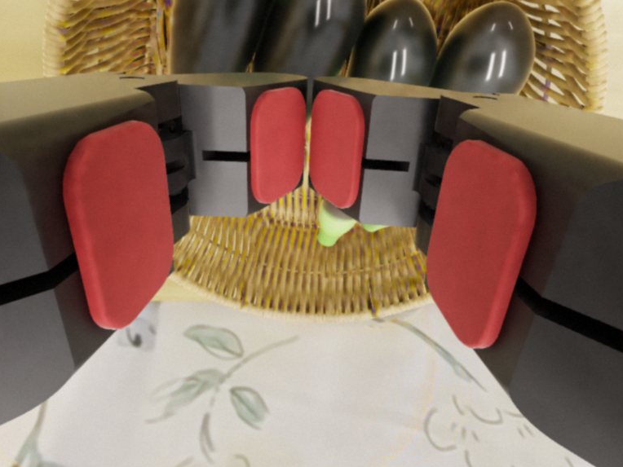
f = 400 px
For the spot at 277,130 and the spot at 35,395, how much farther from the camera is the first?
=> ~6.2 centimetres
How far would I have to move to get from the spot at 35,395 to the spot at 277,130 in a straight line?
=> ~8.9 centimetres
How far off is the spot at 501,317 from whoever took this picture?
=> ~6.4 centimetres
